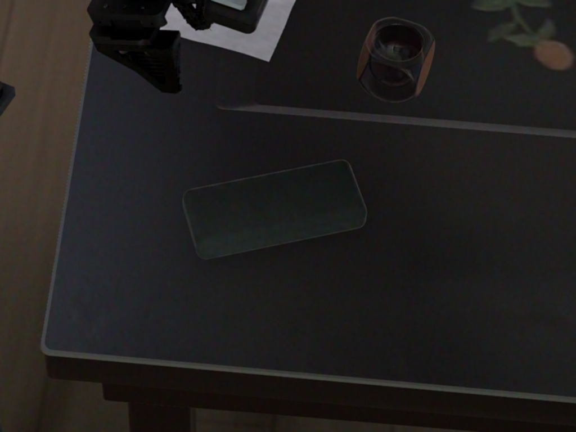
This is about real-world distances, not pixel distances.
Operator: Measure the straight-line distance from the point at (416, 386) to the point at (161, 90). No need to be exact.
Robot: Around 1 ft, point to point.
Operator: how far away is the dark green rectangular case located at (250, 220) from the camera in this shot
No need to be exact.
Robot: It's about 5 ft away.
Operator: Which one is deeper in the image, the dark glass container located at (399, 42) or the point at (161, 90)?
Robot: My answer is the dark glass container located at (399, 42).
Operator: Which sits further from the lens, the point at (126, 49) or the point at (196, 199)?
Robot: It would be the point at (196, 199).
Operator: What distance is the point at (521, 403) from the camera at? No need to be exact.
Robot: Around 5 ft.
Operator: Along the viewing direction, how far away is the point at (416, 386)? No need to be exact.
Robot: Maybe 5 ft.
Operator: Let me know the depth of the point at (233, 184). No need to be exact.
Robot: Somewhere near 5 ft.
